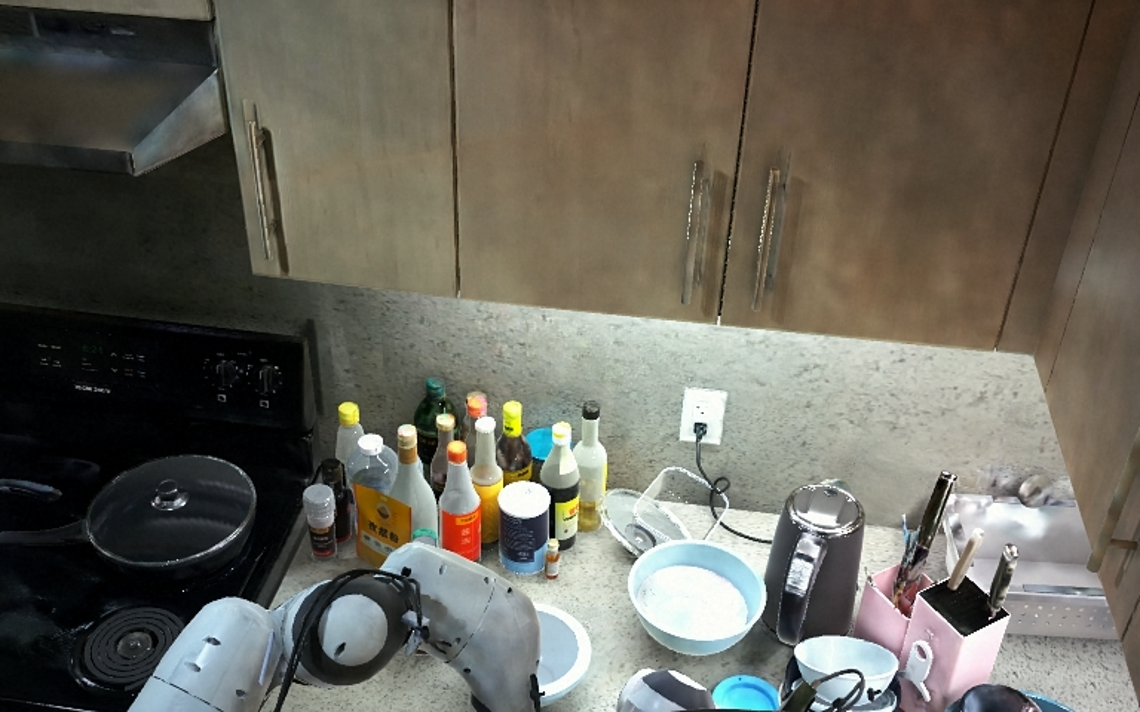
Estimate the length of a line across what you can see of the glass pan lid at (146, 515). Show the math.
Actual size ≈ 26.7 cm
Opposite edges: (86, 529), (255, 492)
Size in the image = √((255 − 86)² + (529 − 492)²) = 173 px
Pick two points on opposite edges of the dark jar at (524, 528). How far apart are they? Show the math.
Actual size ≈ 16.0 cm
Opposite edges: (524, 482), (524, 575)
Size in the image = 575 − 482 = 93 px
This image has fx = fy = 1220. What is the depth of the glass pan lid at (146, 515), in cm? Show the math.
Distance from the camera = focal length × actual size ÷ size in the image = 1220 × 26.7 ÷ 173 = 188.3 cm
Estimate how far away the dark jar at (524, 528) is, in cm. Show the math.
Distance from the camera = focal length × actual size ÷ size in the image = 1220 × 16.0 ÷ 93 = 209.9 cm
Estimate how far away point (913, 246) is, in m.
1.569
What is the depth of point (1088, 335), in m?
1.416
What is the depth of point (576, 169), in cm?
157.2
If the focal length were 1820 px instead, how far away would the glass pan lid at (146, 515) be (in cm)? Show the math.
Distance from the camera = focal length × actual size ÷ size in the image = 1820 × 26.7 ÷ 173 = 280.9 cm
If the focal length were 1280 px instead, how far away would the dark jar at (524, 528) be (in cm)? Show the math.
Distance from the camera = focal length × actual size ÷ size in the image = 1280 × 16.0 ÷ 93 = 220.2 cm
